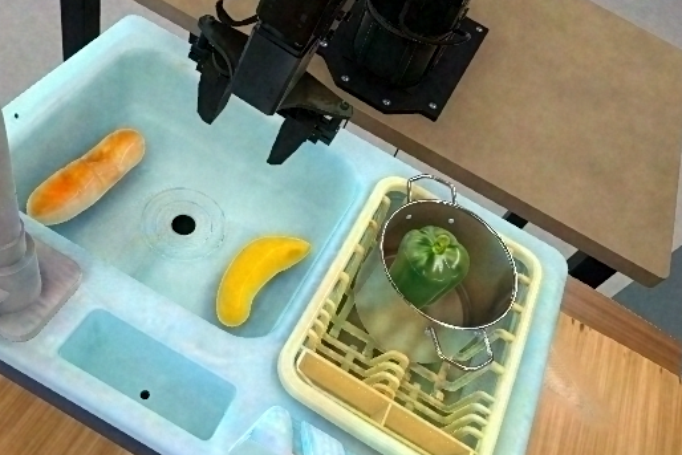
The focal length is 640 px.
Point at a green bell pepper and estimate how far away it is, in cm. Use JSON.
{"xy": [417, 267], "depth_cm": 41.9}
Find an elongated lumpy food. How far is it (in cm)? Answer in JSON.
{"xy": [106, 169], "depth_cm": 44.7}
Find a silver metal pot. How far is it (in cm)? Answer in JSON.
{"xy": [449, 328], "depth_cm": 39.4}
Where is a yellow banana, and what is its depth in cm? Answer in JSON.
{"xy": [234, 309], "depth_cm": 41.8}
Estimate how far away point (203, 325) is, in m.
0.368
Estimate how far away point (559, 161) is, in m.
0.707
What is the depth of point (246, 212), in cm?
49.2
